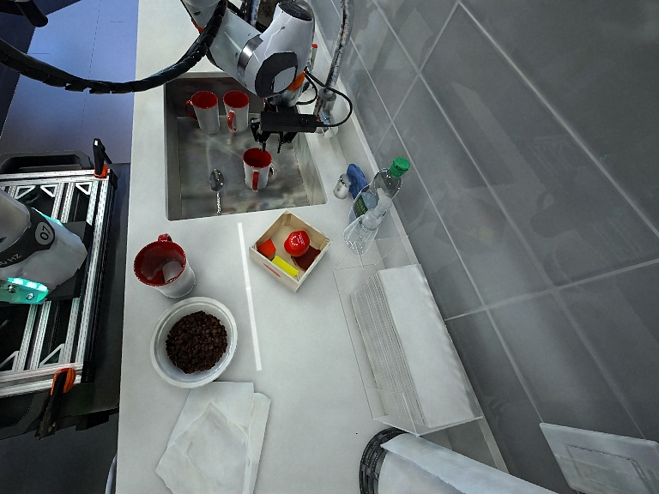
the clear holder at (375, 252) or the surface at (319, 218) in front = the clear holder at (375, 252)
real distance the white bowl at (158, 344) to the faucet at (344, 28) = 74.7 cm
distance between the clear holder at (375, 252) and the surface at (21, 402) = 73.7 cm
